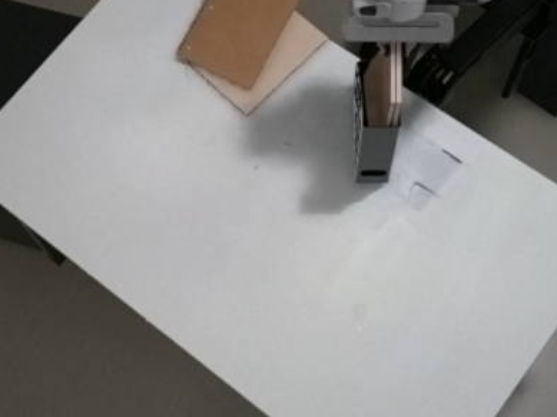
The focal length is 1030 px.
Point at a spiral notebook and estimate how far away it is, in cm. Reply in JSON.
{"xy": [291, 48], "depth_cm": 234.9}
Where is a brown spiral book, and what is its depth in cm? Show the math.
Position in the image: (231, 29)
Edge pixels: (203, 1), (276, 41)
Size in pixels = sqrt((276 - 203)**2 + (41 - 1)**2) = 83 px
Actual size ~ 19.9 cm
Depth = focal length * actual size / size in pixels = 1030 * 19.9 / 83 = 247.0 cm
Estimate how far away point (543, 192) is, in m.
2.172
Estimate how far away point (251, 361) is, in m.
2.107
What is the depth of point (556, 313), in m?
2.078
